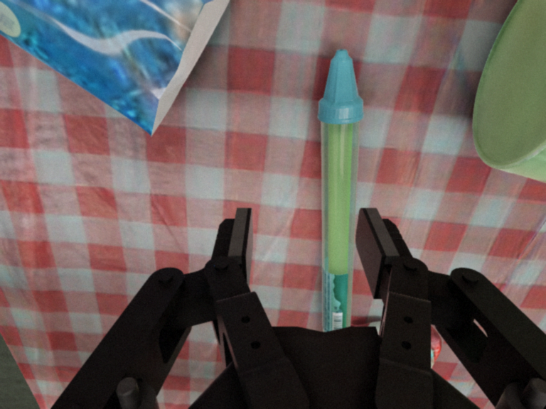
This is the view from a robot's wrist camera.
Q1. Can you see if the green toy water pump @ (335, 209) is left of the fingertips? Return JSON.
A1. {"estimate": false}

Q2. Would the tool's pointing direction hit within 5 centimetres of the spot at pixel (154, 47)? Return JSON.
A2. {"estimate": false}

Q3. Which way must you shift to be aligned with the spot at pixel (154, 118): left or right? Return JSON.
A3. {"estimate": "left"}

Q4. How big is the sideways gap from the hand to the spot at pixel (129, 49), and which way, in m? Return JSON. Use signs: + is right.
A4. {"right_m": -0.090}

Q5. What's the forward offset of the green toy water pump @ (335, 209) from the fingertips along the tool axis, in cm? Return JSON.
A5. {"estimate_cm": 10.2}

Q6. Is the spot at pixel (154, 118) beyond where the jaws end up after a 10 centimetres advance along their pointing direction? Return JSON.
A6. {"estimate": false}

